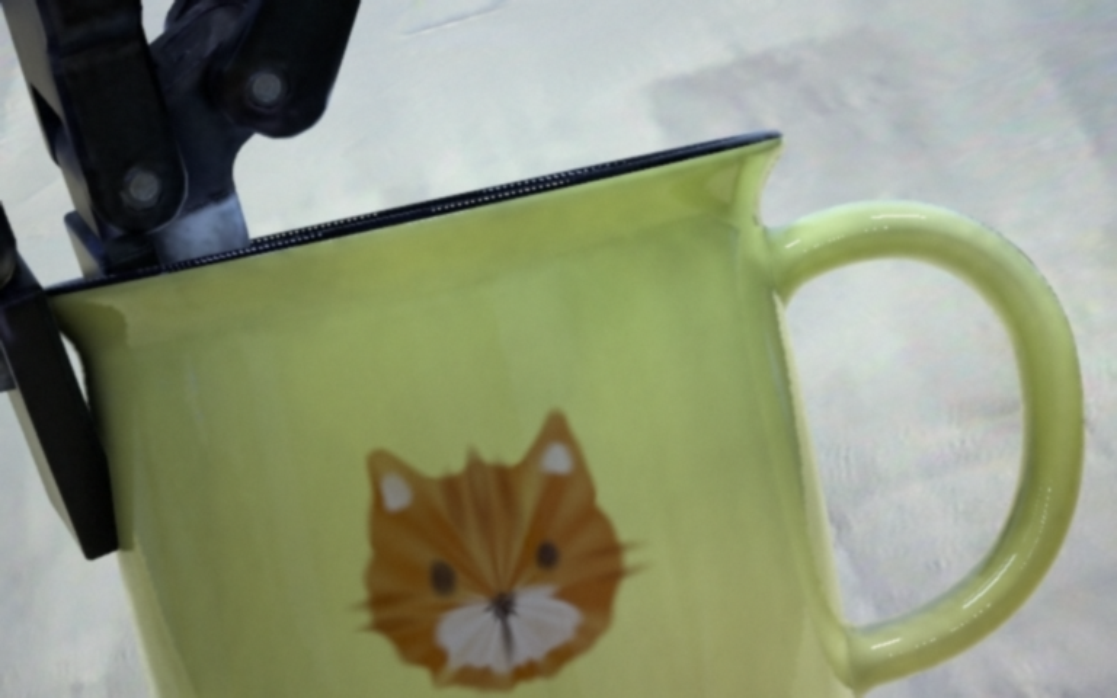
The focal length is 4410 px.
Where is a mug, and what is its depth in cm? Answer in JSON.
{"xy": [550, 502], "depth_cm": 50.7}
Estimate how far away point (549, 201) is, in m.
0.503
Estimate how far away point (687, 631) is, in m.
0.514
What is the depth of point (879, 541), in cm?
68.6
